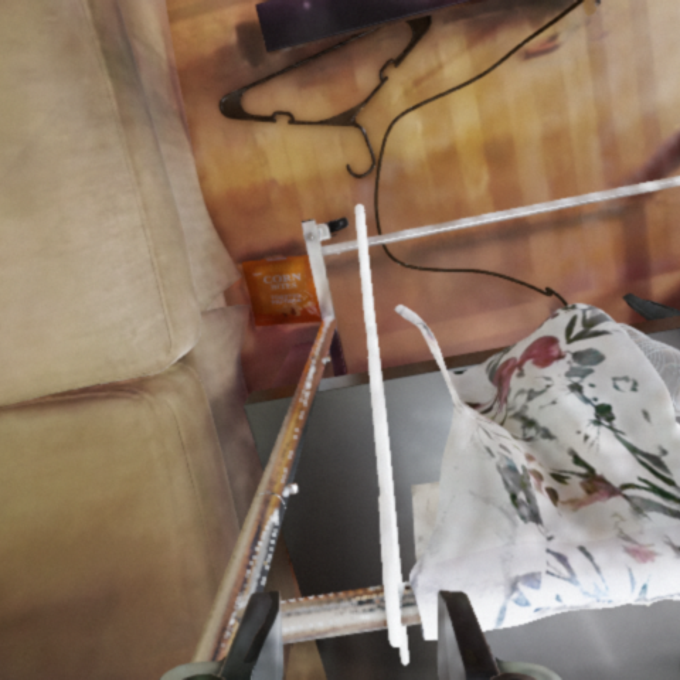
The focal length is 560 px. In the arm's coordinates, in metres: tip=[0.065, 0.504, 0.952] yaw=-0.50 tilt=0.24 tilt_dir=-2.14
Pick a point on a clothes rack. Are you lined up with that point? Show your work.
Clothes rack: at (231, 608)
Going straight down, the gripper lands at: (368, 250)
Gap right in the image ≈ -0.070 m
Gap up in the image ≈ -0.107 m
Image right, in the arm's axes = (cos(yaw), sin(yaw)) = (cos(-0.50), sin(-0.50)) = (0.878, -0.479)
Image up, in the arm's axes = (-sin(yaw), cos(yaw)) = (0.479, 0.878)
Move = gap right × image right + gap up × image up = -0.070 × (0.878, -0.479) + (-0.107) × (0.479, 0.878) = (-0.113, -0.060) m
Target = tip + move = (0.065, 0.504) + (-0.113, -0.060) = (-0.048, 0.444) m
Distance to move = √((-0.113)² + (-0.060)²) = 0.128 m
Lined up (within 0.02 m)? 0.128 ≥ 0.02, so no
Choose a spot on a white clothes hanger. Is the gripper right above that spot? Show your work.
White clothes hanger: at (394, 624)
Going straight down, the gripper lands at: (368, 250)
Gap right in the image ≈ 0.014 m
Gap up in the image ≈ -0.099 m
Image right, in the arm's axes = (cos(yaw), sin(yaw)) = (cos(-0.50), sin(-0.50)) = (0.878, -0.479)
Image up, in the arm's axes = (-sin(yaw), cos(yaw)) = (0.479, 0.878)
Move = gap right × image right + gap up × image up = 0.014 × (0.878, -0.479) + (-0.099) × (0.479, 0.878) = (-0.035, -0.094) m
Target = tip + move = (0.065, 0.504) + (-0.035, -0.094) = (0.030, 0.410) m
Distance to move = √((-0.035)² + (-0.094)²) = 0.100 m
Lined up (within 0.02 m)? 0.100 ≥ 0.02, so no
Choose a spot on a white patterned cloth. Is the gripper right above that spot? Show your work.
White patterned cloth: at (547, 516)
Going straight down, the gripper lands at: (368, 250)
Gap right in the image ≈ 0.104 m
Gap up in the image ≈ -0.073 m
Image right, in the arm's axes = (cos(yaw), sin(yaw)) = (cos(-0.50), sin(-0.50)) = (0.878, -0.479)
Image up, in the arm's axes = (-sin(yaw), cos(yaw)) = (0.479, 0.878)
Move = gap right × image right + gap up × image up = 0.104 × (0.878, -0.479) + (-0.073) × (0.479, 0.878) = (0.056, -0.114) m
Target = tip + move = (0.065, 0.504) + (0.056, -0.114) = (0.121, 0.390) m
Distance to move = √(0.056² + (-0.114)²) = 0.127 m
Lined up (within 0.02 m)? 0.127 ≥ 0.02, so no
